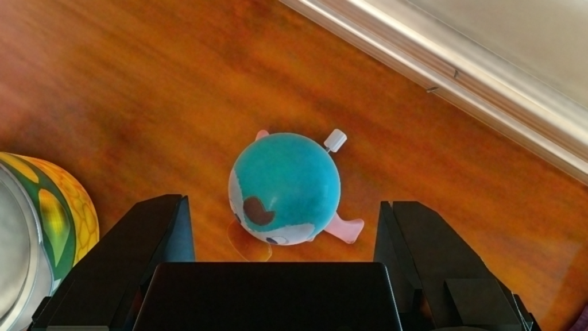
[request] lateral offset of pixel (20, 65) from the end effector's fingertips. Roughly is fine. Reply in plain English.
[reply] Looks like 4in to the left.
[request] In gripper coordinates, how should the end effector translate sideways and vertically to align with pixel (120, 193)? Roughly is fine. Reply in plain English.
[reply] Go 3in to the left and 1in down.
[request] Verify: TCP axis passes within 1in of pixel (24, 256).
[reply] No.
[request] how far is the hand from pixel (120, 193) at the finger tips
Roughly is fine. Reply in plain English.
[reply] The gap is 4in.
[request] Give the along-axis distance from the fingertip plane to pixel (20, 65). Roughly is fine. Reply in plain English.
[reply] 3in along the approach axis.
